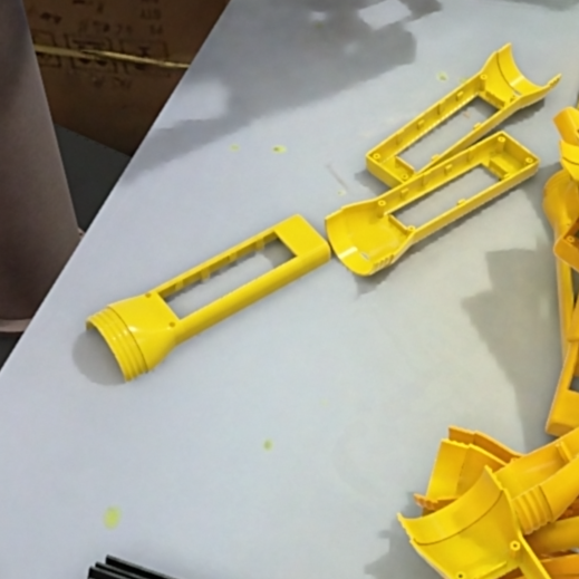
checking depth order, pixel x=78, y=46 or pixel x=205, y=237 nearer the camera? Return JSON.
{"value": "pixel x=205, y=237"}
What is the depth value of pixel x=182, y=546 (cm)? Return JSON.
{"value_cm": 58.3}
Give the depth of pixel x=162, y=348 relative to the camera. Measure in cm. Return JSON.
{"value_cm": 65.8}
What's the depth of pixel x=556, y=245 in this frame (cm)? Return JSON.
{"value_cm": 64.0}
How far into the scene is pixel x=442, y=444, counting from the camera (cm)? Return JSON.
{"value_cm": 55.9}
Pixel x=422, y=473 is how far from the camera (cm)? Return JSON.
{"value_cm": 61.1}
